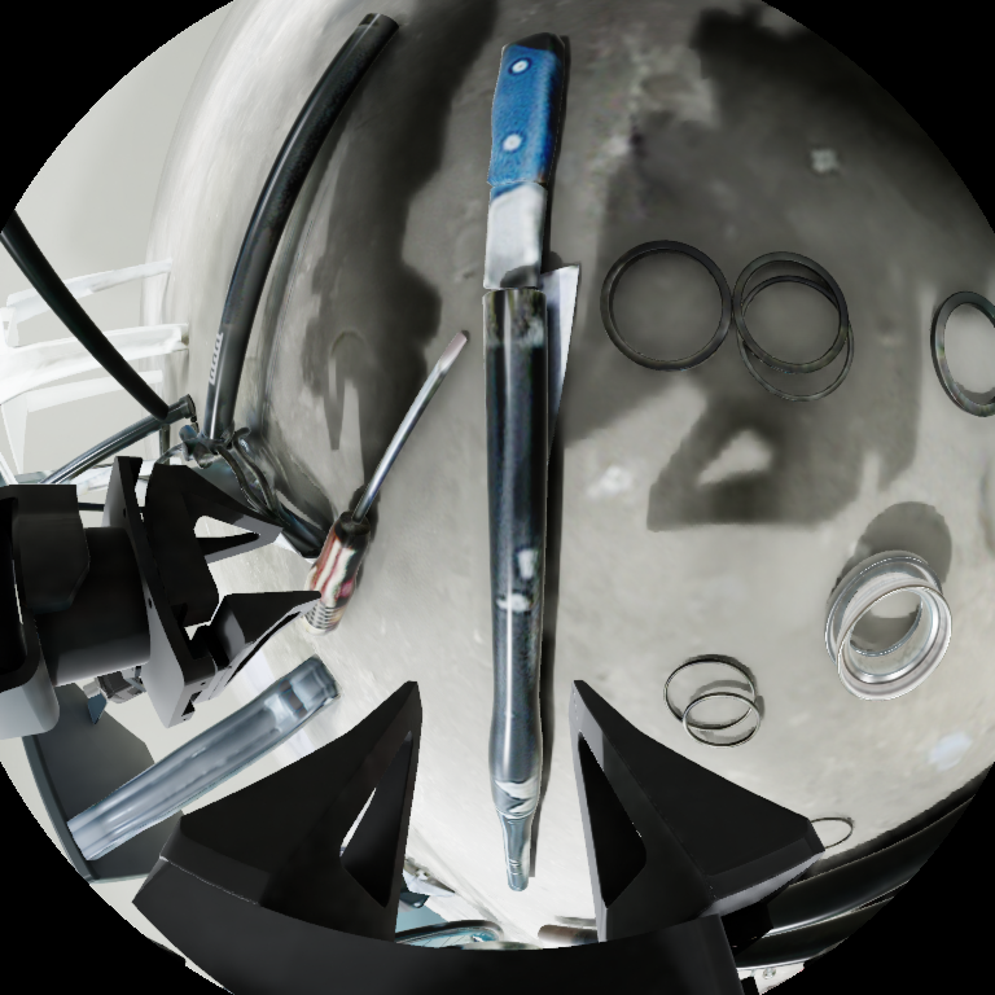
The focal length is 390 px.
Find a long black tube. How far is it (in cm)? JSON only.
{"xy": [511, 438], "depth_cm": 12.2}
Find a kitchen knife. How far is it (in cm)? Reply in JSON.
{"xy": [516, 174], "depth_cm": 10.2}
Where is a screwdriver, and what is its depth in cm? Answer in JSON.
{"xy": [332, 578], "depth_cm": 22.6}
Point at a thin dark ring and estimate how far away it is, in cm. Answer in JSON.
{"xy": [767, 259], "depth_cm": 7.7}
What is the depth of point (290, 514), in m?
0.27
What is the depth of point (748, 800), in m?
0.04
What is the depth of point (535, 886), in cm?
26.9
